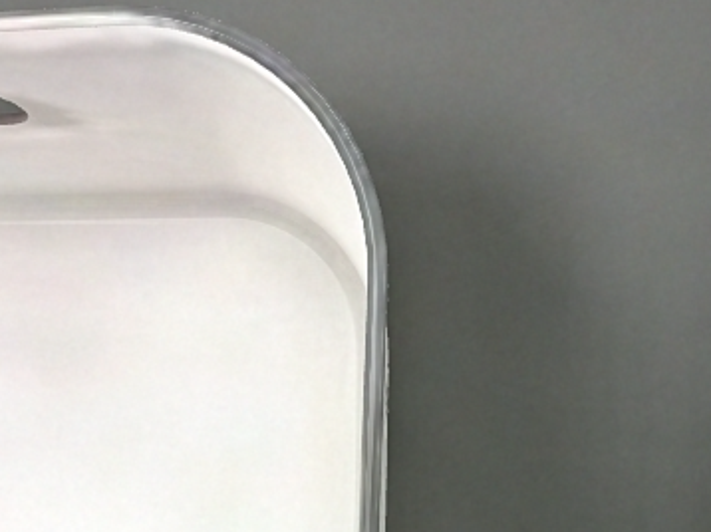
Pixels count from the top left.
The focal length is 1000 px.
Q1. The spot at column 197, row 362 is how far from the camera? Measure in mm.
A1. 231 mm

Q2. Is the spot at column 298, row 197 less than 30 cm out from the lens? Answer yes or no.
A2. Yes

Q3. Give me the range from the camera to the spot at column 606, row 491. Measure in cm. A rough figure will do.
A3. 21 cm

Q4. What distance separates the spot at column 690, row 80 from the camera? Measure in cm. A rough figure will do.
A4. 22 cm

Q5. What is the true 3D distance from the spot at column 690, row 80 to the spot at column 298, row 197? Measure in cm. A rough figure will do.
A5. 9 cm

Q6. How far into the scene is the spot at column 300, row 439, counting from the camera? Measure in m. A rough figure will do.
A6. 0.22 m

